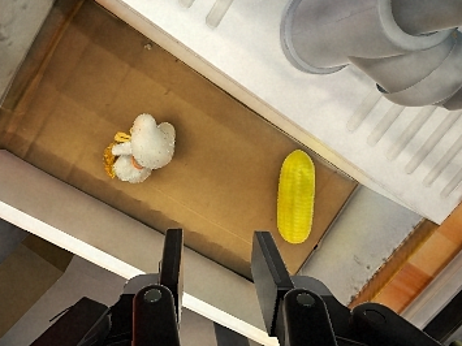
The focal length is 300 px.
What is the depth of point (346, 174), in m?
0.299
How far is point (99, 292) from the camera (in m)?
0.851
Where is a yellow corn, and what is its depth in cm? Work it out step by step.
Location: (292, 202)
Edges: (292, 243), (299, 149)
Span in pixels = sqrt((299 - 292)**2 + (243 - 149)**2) = 94 px
Actual span ~ 9.0 cm
Depth = focal length * actual span / span in pixels = 300 * 9.0 / 94 = 28.7 cm
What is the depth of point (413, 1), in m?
0.096
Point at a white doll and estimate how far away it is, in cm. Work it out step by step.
Location: (142, 151)
Edges: (109, 174), (171, 124)
Span in pixels = sqrt((171 - 109)**2 + (174 - 124)**2) = 80 px
Actual span ~ 6.8 cm
Depth = focal length * actual span / span in pixels = 300 * 6.8 / 80 = 25.5 cm
